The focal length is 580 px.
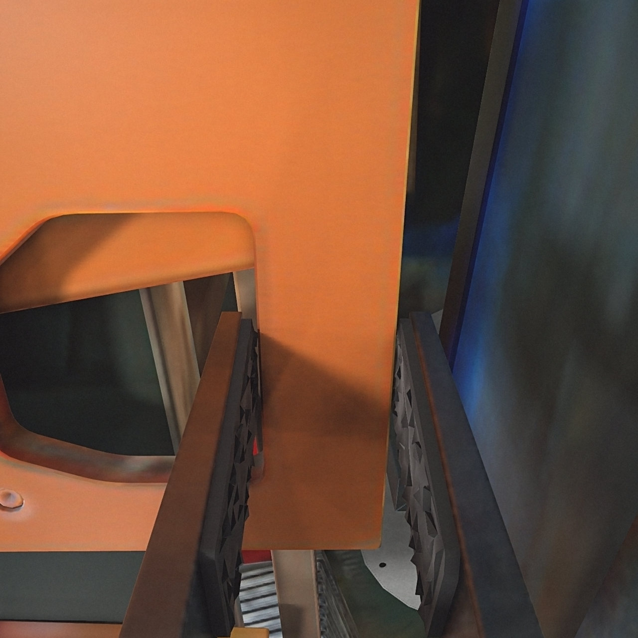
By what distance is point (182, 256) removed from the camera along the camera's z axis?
130mm

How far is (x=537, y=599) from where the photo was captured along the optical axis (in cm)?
27.6

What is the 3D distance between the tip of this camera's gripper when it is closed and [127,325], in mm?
58

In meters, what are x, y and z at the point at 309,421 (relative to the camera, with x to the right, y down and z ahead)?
(-0.002, 0.021, 0.122)

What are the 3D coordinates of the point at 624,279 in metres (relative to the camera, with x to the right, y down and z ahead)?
(0.107, -0.014, 0.204)

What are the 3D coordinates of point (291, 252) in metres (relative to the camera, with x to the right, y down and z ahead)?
(-0.005, -0.012, 0.105)

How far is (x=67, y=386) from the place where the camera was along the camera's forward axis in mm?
157

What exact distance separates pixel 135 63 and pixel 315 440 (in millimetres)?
79

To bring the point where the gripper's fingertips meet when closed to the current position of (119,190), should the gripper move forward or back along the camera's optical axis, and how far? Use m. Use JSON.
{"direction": "back", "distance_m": 0.021}

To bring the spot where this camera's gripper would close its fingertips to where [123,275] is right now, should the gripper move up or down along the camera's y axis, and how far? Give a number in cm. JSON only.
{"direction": "up", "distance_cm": 1.8}

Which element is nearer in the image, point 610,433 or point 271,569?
point 610,433

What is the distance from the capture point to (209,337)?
1.382ft

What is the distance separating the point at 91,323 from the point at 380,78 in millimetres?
96

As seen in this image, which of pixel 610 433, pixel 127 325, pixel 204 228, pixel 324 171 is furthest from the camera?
pixel 610 433

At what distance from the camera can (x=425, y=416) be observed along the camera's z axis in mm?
93

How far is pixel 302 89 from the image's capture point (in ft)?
0.305

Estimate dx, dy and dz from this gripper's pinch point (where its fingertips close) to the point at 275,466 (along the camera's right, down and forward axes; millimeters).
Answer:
(-11, 24, 6)

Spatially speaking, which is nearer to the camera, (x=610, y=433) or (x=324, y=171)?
(x=324, y=171)

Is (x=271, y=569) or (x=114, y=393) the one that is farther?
(x=271, y=569)

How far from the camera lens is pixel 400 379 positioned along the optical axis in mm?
110

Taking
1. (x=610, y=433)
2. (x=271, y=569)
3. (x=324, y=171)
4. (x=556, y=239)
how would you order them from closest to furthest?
1. (x=324, y=171)
2. (x=610, y=433)
3. (x=556, y=239)
4. (x=271, y=569)

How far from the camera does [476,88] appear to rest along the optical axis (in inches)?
34.00

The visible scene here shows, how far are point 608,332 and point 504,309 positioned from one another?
0.345ft

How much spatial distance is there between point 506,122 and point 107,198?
0.271m

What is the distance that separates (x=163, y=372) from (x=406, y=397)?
80mm

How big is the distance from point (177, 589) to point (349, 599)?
143.6 centimetres

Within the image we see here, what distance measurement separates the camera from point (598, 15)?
223 millimetres
